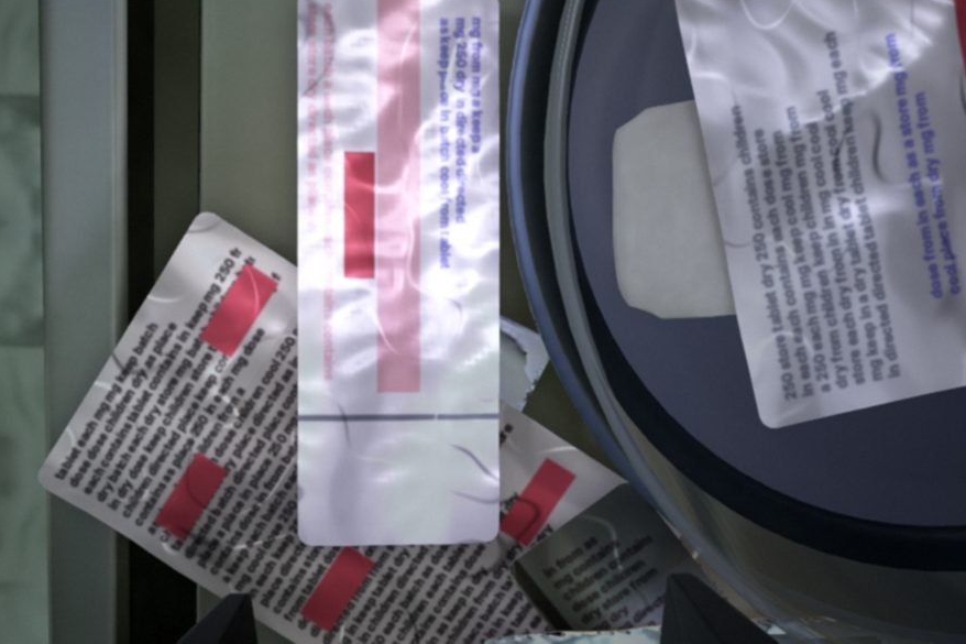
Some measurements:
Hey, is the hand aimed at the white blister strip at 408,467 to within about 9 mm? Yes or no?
No.
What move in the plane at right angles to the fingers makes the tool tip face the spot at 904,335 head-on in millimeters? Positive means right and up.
(87, 11)
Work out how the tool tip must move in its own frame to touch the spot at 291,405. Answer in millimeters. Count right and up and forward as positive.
(-34, -13, 74)
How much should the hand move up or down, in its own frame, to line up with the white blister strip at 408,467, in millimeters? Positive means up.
-21
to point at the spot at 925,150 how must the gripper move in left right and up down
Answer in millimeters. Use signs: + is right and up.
(89, 44)
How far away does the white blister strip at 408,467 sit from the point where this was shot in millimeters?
176
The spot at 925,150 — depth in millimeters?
158
